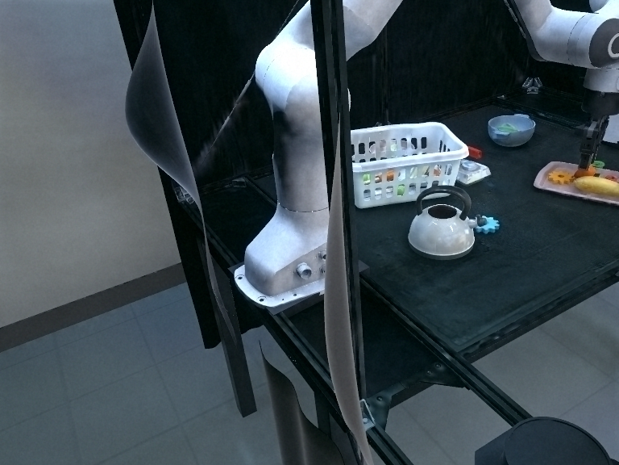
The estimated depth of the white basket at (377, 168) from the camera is 107.2 cm.
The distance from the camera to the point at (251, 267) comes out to 89.6 cm.
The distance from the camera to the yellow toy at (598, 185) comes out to 109.5 cm.
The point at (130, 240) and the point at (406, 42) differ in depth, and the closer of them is the point at (406, 42).
